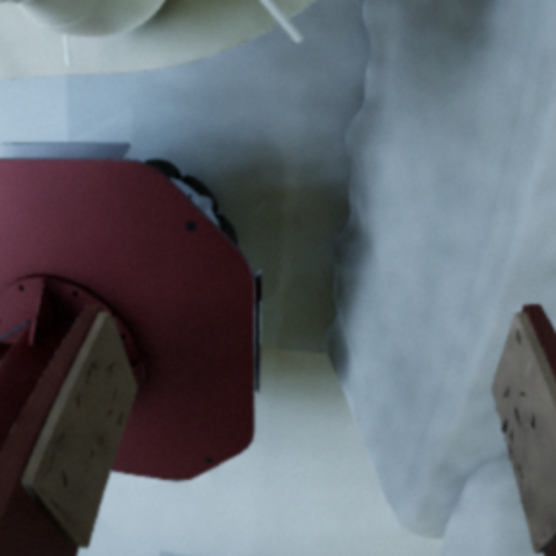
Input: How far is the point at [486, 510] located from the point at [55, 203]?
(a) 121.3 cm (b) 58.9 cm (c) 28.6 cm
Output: (b)
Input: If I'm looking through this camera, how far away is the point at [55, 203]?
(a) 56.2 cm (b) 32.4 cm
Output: (a)
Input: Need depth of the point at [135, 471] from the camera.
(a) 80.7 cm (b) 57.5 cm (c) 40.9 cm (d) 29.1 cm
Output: (a)
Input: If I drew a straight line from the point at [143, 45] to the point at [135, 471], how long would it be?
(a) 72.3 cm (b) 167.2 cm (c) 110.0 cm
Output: (a)
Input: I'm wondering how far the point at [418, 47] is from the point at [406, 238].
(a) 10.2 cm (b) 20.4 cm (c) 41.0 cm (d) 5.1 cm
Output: (b)
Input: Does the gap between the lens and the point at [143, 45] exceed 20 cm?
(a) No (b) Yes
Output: (b)
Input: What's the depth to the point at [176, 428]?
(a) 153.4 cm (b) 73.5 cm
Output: (b)
